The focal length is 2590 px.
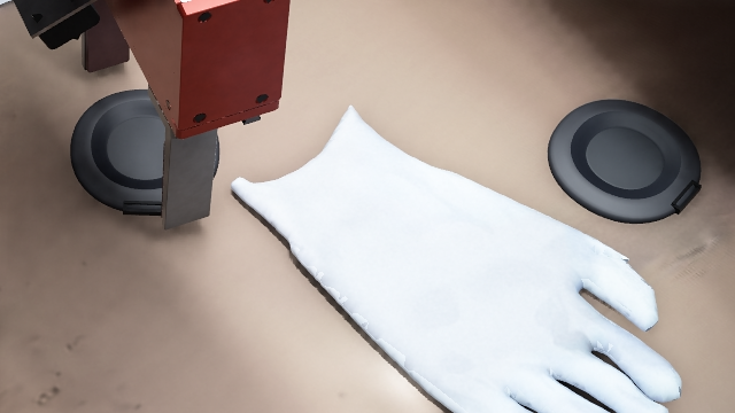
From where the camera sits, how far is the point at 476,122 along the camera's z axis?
1144mm

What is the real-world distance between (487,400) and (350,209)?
0.107 metres

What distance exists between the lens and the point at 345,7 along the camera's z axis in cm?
117.1

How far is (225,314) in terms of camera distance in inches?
42.41

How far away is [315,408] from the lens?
1054 millimetres

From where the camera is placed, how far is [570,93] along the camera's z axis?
1.159 meters

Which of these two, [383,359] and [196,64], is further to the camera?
[383,359]

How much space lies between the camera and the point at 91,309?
42.22 inches

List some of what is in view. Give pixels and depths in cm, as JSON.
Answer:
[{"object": "white cotton glove", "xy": [410, 232], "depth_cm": 109.7}, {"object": "dark round container", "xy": [632, 161], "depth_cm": 113.7}]

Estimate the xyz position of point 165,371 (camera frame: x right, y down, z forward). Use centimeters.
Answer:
(-8.2, 6.7, 105.9)

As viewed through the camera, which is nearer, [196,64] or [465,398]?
[196,64]

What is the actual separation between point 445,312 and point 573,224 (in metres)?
0.080

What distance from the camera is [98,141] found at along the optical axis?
1.118m

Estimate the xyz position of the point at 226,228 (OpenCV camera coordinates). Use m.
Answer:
(-0.060, 0.010, 1.101)

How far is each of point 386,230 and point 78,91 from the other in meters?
0.152

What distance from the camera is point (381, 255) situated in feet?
3.572

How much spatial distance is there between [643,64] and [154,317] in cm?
26.1
